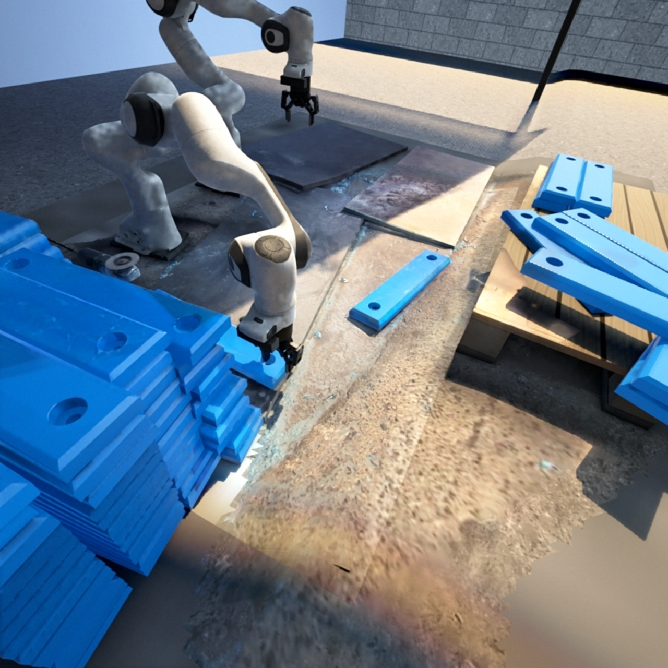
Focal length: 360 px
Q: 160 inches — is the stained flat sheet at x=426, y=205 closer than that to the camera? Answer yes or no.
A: yes
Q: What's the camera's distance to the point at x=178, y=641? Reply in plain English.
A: The point at x=178, y=641 sits 21.4 inches from the camera.
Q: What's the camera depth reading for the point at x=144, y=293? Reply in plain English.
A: The point at x=144, y=293 lies at roughly 26.4 inches from the camera.
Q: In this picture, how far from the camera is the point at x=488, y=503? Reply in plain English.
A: By my estimate, the point at x=488, y=503 is 26.1 inches from the camera.
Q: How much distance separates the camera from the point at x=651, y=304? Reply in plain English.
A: The distance between the lens and the point at x=651, y=304 is 29.9 inches.
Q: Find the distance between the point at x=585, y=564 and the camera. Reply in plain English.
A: The distance between the lens and the point at x=585, y=564 is 23.9 inches.
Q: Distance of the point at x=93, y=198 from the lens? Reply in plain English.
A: The distance between the lens and the point at x=93, y=198 is 60.0 inches.
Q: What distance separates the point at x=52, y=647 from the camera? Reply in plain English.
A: The point at x=52, y=647 sits 17.8 inches from the camera.
